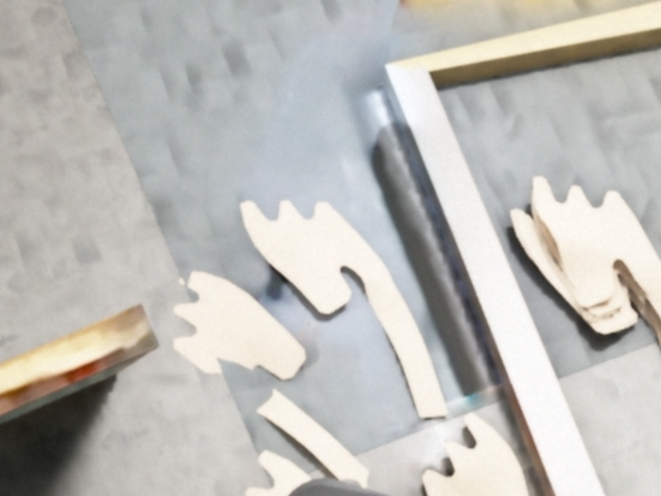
> Find the distance between the spot at pixel (x=636, y=244) and the camera.
A: 1.29 m
B: 1.82 m
C: 3.64 m
D: 2.57 m
B
> Could you tell me how far apart the spot at pixel (x=513, y=221) and the spot at pixel (x=145, y=347) really are?
A: 0.52 m
B: 0.78 m
A
> How far away does the spot at pixel (x=596, y=257) sit from the point where this was shot?
A: 3.61 m
B: 1.82 m
B
> How far is the spot at pixel (x=227, y=326) from me, looking through this camera?
A: 2.54 m
B: 1.81 m
B
> Next, the distance between the spot at pixel (x=320, y=303) and the spot at pixel (x=472, y=214).
A: 0.14 m
B: 0.07 m
A
> is the spot at pixel (x=320, y=303) behind the spot at pixel (x=145, y=347) depth-wise
A: No
B: Yes
B
> What is the depth value of the spot at pixel (x=472, y=214)?
A: 16.10 m
B: 3.78 m
C: 7.80 m
D: 1.83 m
D
> Please report the distance between the lens and the spot at pixel (x=513, y=221).
A: 0.92 m
B: 1.84 m
B
